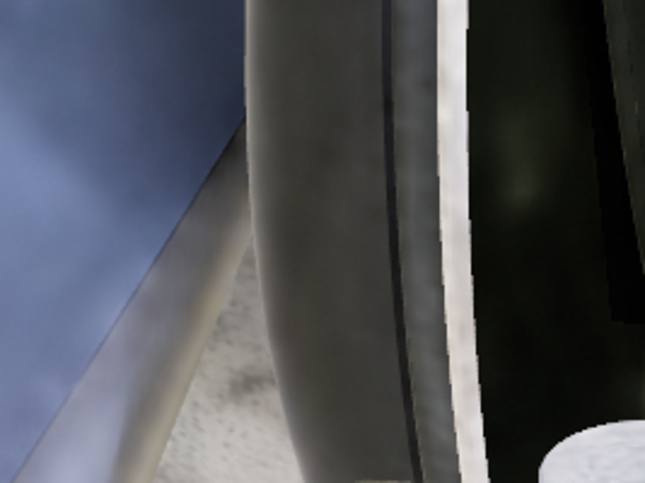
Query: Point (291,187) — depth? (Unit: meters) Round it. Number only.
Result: 0.21
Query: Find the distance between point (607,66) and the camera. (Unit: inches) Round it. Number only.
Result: 11
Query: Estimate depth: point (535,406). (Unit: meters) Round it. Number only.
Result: 0.31
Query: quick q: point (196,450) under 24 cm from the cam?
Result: No.
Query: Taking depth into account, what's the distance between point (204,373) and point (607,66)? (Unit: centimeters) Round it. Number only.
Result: 11
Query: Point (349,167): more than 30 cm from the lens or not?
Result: No.
